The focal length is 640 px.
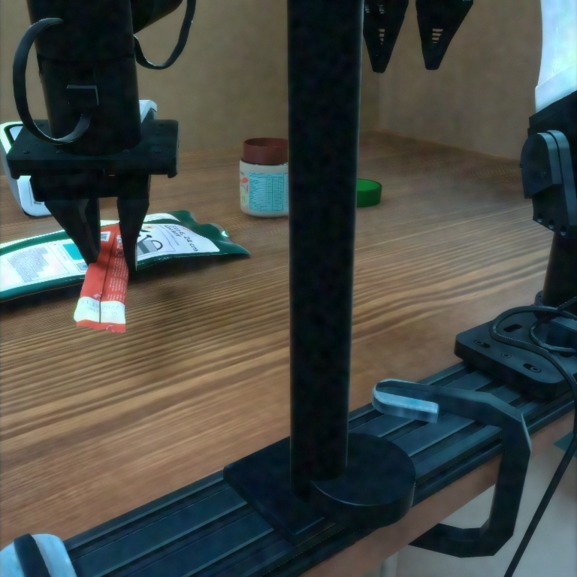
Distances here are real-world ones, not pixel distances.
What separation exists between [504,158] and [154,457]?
0.905 metres

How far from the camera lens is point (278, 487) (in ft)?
0.925

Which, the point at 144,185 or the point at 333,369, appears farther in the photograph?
the point at 144,185

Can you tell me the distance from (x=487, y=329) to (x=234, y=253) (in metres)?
0.294

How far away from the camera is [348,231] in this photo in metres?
0.228

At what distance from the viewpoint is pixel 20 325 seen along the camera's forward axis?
18.95 inches

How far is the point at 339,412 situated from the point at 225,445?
11.9 centimetres

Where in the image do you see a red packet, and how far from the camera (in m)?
[94,307], 0.403 m

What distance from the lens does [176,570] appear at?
0.251 m

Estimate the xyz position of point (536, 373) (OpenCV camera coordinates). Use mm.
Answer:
(140, 48, 359)

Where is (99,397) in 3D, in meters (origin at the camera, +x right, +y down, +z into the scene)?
(-0.117, 0.068, 0.395)

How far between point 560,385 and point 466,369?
0.208ft

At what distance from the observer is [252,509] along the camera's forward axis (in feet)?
0.952

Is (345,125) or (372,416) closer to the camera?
(345,125)

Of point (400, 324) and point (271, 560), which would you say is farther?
point (400, 324)

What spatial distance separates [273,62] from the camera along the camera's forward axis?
3.682 feet

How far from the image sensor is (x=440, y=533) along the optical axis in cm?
38.4

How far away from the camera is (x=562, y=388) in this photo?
1.173 feet
